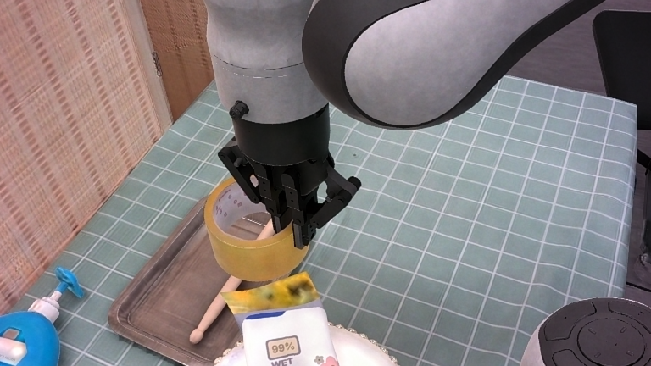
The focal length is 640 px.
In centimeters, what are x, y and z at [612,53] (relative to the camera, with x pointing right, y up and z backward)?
(72.7, 32.8, -163.0)

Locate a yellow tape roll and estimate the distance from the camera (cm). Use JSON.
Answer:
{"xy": [231, 254], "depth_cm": 58.0}

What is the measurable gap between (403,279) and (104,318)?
1.277 feet

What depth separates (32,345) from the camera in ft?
2.399

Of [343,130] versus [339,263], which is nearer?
[339,263]

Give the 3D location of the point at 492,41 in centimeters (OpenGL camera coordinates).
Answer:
(7.9, 6.6, -30.3)

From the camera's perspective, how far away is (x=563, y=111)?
106.7 cm

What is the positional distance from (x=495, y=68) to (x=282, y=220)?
0.302 m

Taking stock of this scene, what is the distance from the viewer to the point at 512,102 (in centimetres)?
109.0

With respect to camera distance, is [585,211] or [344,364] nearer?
[344,364]

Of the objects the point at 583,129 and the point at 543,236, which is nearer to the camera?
the point at 543,236

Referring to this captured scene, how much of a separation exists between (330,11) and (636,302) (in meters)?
0.226

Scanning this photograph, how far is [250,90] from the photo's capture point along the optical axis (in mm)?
428

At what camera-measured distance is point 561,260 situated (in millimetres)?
844

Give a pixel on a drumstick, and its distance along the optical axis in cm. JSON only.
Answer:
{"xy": [203, 326], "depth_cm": 79.2}

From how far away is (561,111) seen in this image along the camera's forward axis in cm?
106.7

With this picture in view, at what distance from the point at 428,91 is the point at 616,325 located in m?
0.158

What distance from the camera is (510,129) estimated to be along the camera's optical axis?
3.420ft

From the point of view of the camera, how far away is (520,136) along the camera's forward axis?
40.49 inches
